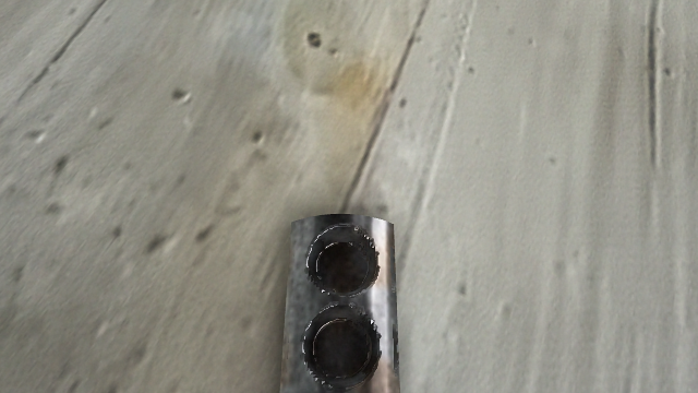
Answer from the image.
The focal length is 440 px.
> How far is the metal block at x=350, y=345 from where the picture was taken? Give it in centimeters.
12.2 centimetres
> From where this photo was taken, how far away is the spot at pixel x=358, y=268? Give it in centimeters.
13.1 centimetres
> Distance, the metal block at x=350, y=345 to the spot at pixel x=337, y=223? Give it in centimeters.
3.4 centimetres
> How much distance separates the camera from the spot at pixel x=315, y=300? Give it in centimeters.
12.1 centimetres
